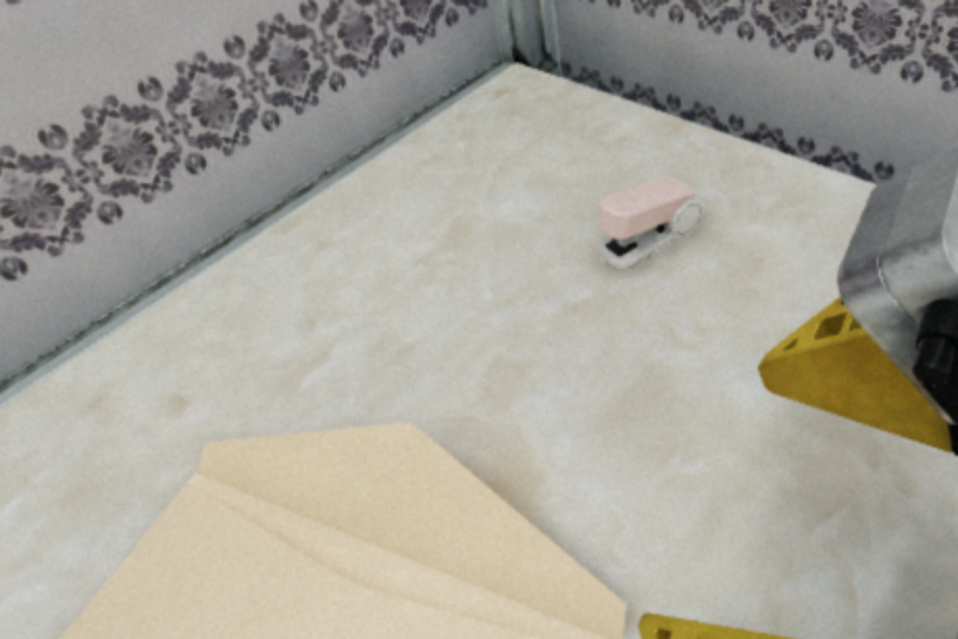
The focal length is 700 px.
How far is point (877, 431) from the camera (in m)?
0.325
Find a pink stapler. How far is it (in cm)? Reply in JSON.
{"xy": [625, 225], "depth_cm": 38.9}
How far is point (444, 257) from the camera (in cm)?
44.0
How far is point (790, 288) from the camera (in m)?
0.392
